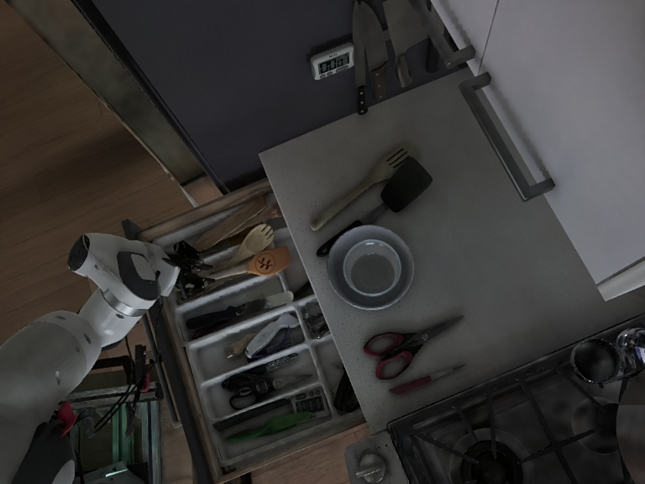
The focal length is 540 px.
Q1. Judging from the image, how far is the black spatula @ [412, 185] from the black-handled scissors @ [284, 381], in mm?
A1. 539

Q2. From the camera, how far is the spreader @ [199, 320], in mm?
A2. 1318

Q3. Find the distance between the black-handled scissors @ [284, 381] and the camera. Report lengths in mm.
A3. 1266

